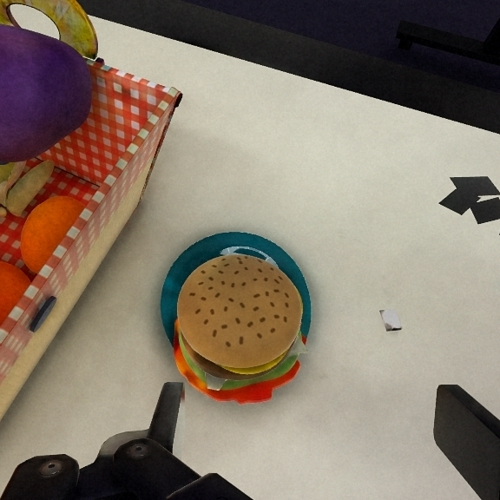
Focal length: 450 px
With respect to the gripper tips, the lateral displacement of the purple oval toy near x=41, y=93 is 11.4 cm left.
With respect to the gripper tips, the lateral displacement of point x=426, y=197 is 12.8 cm right.
With respect to the gripper tips, the lateral displacement of the toy hamburger is 1.4 cm left.
